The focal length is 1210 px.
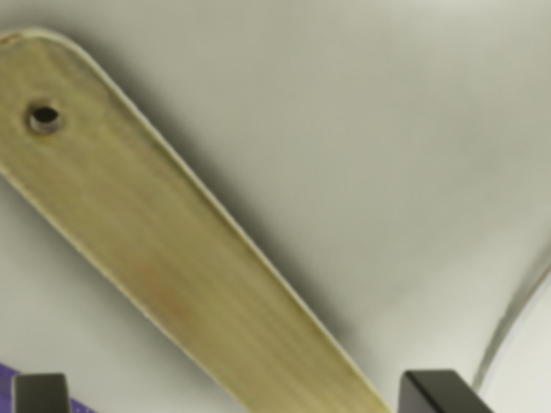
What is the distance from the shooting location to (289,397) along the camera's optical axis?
266 millimetres

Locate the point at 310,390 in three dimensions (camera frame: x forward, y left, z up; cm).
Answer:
(26.7, -0.7, -4.0)

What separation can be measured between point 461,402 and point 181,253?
0.334 feet

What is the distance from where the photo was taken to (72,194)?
240 millimetres

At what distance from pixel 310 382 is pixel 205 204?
0.158 feet

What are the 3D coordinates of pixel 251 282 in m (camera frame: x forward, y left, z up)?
(0.255, 0.005, -0.016)

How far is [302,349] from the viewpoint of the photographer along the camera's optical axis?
26.2cm

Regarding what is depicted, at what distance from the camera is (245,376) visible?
0.262 m

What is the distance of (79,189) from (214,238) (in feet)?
0.098

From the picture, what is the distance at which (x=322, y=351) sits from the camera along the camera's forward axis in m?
0.263

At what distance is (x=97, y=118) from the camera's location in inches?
9.28

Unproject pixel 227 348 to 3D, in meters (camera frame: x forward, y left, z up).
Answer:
(0.259, 0.010, -0.030)

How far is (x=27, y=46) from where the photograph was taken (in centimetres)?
22.8

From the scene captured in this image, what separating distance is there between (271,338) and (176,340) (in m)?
0.020

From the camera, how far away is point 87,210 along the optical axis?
0.795 ft

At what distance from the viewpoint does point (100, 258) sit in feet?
0.809
